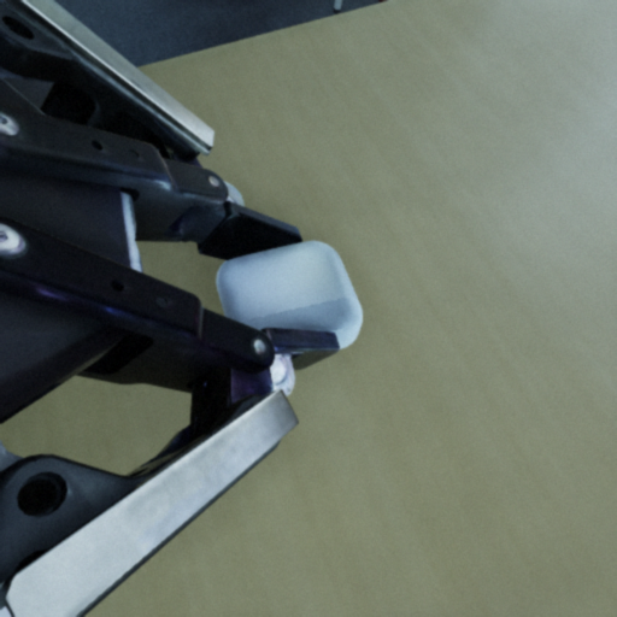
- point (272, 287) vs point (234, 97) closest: point (272, 287)
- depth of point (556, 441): 16.4 centimeters
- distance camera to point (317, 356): 13.1 centimeters
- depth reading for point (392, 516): 15.2 centimeters
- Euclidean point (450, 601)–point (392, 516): 3.4 centimeters
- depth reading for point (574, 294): 19.3 centimeters
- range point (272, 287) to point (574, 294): 15.7 centimeters
